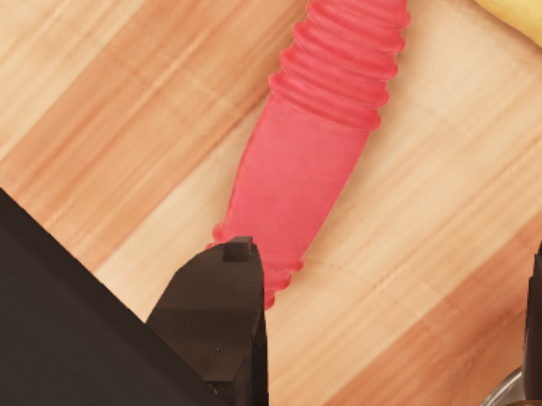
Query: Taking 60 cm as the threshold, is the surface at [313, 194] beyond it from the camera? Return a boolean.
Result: False
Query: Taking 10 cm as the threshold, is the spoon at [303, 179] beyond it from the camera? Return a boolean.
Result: True
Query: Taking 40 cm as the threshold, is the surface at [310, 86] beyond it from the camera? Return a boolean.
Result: False
